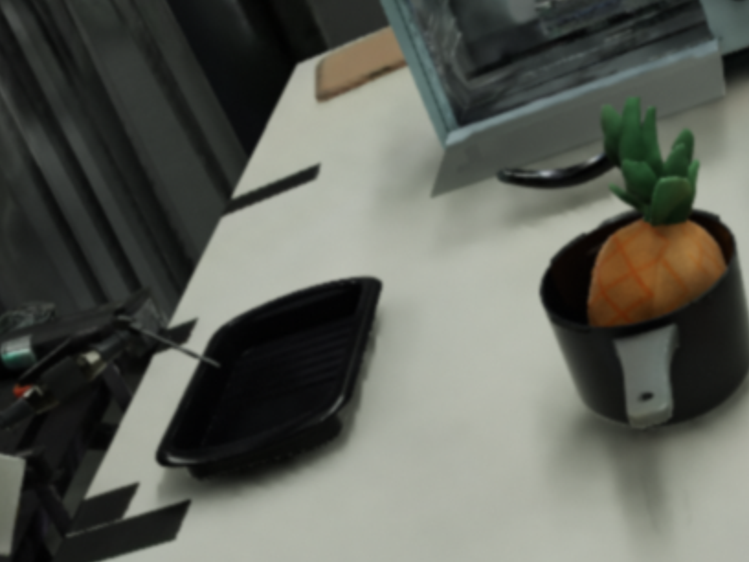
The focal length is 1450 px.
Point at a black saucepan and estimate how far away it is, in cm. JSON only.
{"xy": [683, 355], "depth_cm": 80.4}
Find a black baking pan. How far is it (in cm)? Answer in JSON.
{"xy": [296, 384], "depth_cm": 111.4}
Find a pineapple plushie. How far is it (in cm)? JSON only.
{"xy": [654, 276], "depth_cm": 80.6}
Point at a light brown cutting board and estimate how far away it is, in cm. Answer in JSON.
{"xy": [366, 54], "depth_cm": 187.1}
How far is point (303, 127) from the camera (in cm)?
174.6
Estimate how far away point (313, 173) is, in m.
1.571
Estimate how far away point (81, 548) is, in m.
1.040
